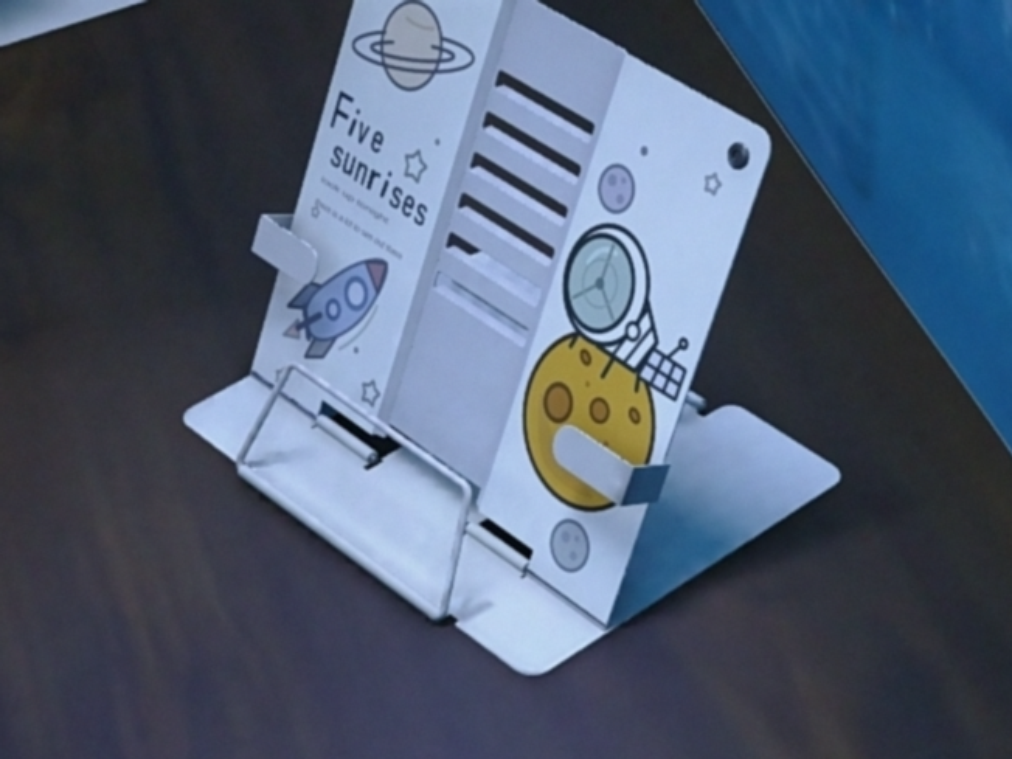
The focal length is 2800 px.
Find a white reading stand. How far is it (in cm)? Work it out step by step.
Location: (357, 317)
Edges: (296, 205), (814, 499)
Apparent size = √((814 − 296)² + (499 − 205)²) = 596 px
Real size ≈ 23.0 cm
Depth = focal length × real size / apparent size = 2800 × 23.0 / 596 = 108.1 cm
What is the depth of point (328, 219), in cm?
107.3
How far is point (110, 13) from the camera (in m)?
1.324
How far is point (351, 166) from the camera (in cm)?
106.1
